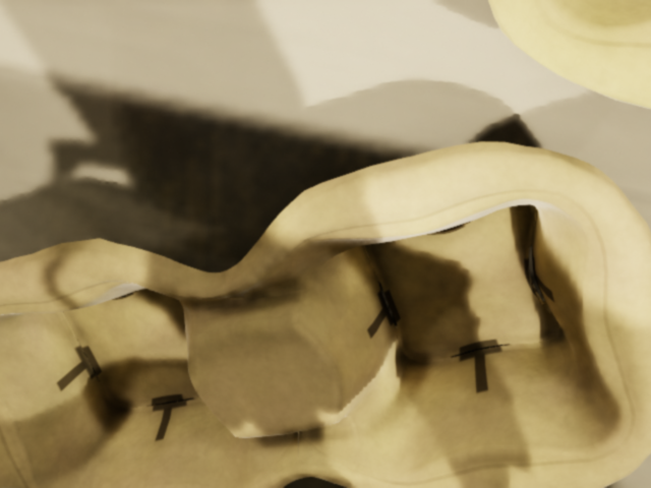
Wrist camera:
From the viewpoint of this photo, point (633, 391) is 20.8 centimeters away.
From the lens, point (240, 223) is about 26.0 centimeters away.
The estimated depth of point (83, 5) from the camera is 23.6 centimeters.
Measured from the camera, point (222, 334) is 22.7 centimeters away.
The camera sees point (197, 162) at a depth of 25.2 centimeters.
Point (645, 201) lies at roughly 23.4 centimeters from the camera.
